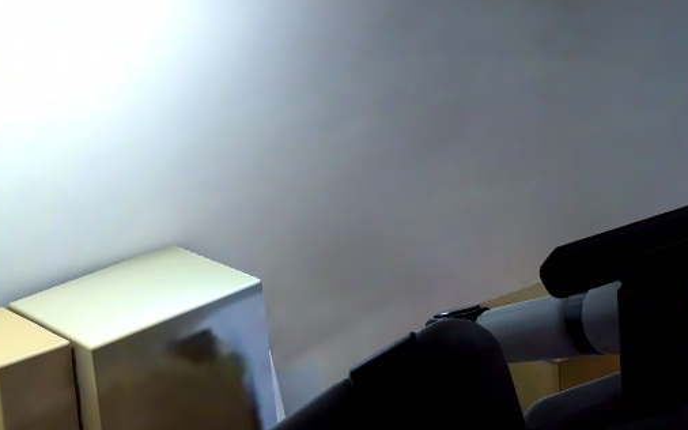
Measured from the camera, pixel (649, 178) is 4.15 m away.
In the real scene, pixel (317, 270) and pixel (392, 49) are separated by 0.26 m, point to point.
The distance of pixel (649, 178) from pixel (549, 319) is about 0.89 m.
The distance between the camera and pixel (549, 319) comes out to 3.29 m.
